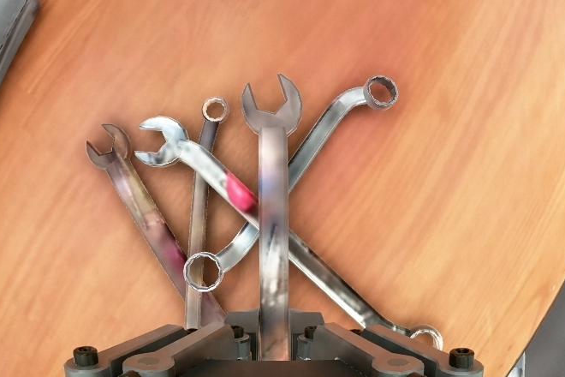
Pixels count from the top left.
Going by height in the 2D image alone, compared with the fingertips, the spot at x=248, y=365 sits lower.
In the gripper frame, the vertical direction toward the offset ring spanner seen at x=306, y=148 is up.
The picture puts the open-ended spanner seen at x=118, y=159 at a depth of 193 mm.
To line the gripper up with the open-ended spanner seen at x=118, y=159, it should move 81 mm left and 77 mm up.
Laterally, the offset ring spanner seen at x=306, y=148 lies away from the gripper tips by 16 mm right.
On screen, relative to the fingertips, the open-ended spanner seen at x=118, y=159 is higher.
